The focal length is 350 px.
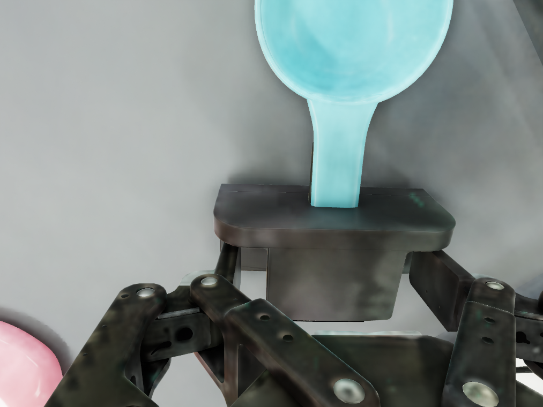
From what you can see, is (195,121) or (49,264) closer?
(195,121)

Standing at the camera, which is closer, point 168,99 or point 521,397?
point 521,397

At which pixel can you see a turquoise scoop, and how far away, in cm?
[380,47], 15.2 cm

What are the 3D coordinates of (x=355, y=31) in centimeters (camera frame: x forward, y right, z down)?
(15.3, 3.7, -7.6)

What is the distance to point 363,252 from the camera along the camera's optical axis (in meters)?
0.135

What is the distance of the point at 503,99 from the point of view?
0.165 m

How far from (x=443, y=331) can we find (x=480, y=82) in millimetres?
139

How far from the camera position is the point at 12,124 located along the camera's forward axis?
6.45 inches

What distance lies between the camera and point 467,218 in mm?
183

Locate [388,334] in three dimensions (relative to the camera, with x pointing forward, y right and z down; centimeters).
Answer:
(9.4, 3.1, 3.5)

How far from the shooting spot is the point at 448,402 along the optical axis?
66mm

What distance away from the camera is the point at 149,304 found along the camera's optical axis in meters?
0.098

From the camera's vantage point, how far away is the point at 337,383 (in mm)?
67

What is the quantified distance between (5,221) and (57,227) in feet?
0.085

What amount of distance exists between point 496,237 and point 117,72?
20.8 centimetres

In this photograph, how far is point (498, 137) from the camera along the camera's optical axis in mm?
171

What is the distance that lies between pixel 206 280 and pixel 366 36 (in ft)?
0.406
